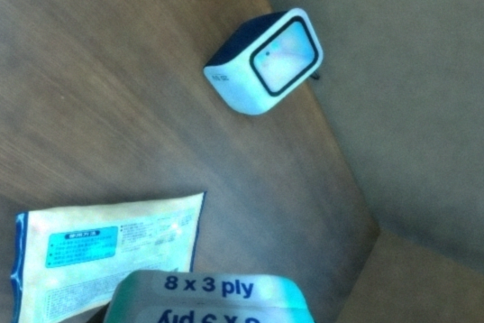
Question: For pointing straight at the barcode scanner located at (252, 84), is the needed shift up or down in the camera frame?
Answer: up

Question: sideways move needed to align with the barcode scanner located at (252, 84)? (in centimeters)
Answer: right: 4.7 centimeters

Question: If the hand keeps moving straight where it points, how far until the fingertips are level with the barcode scanner located at (252, 84)? (in centimeters)
Answer: 27.0 centimeters

